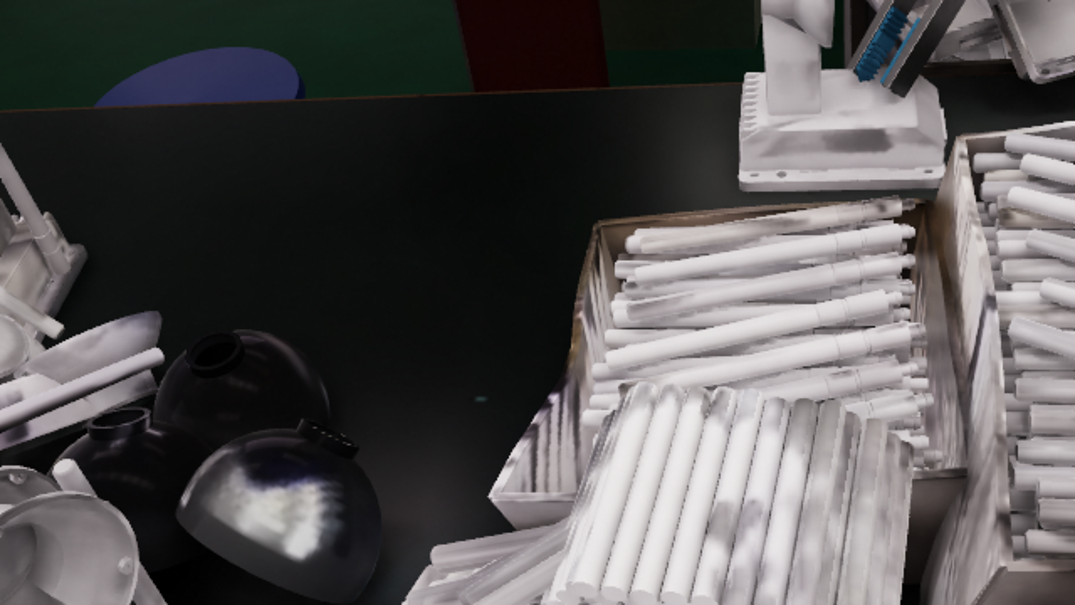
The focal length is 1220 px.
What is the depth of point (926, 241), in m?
0.67
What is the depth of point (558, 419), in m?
0.61
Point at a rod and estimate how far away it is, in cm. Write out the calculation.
Location: (790, 220)
Opposite edges: (641, 245), (915, 203)
Apparent size = sqrt((915 - 641)^2 + (245 - 203)^2) = 277 px
Physical size: about 15.2 cm
Distance from the camera = focal length * physical size / apparent size = 1220 * 15.2 / 277 = 66.9 cm
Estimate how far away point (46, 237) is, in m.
0.82
